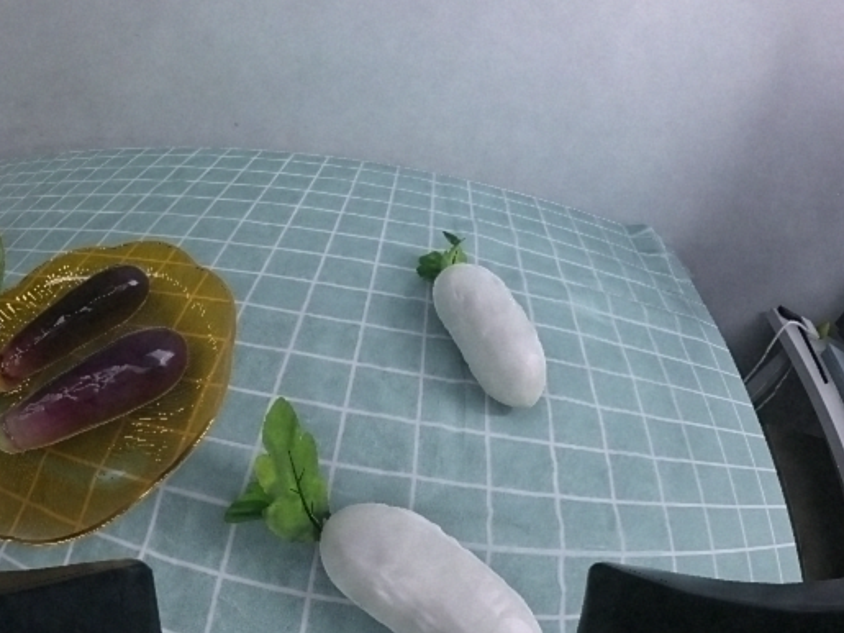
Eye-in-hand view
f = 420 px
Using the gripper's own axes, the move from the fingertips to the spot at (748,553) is 296 mm to the right, 87 mm down and 162 mm forward.
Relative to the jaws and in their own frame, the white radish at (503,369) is 80 mm to the right, 62 mm up and 187 mm forward.
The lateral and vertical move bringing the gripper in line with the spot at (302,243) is 70 mm to the left and 189 mm up.
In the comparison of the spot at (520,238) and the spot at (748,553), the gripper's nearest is the spot at (748,553).
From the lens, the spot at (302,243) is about 372 mm away.
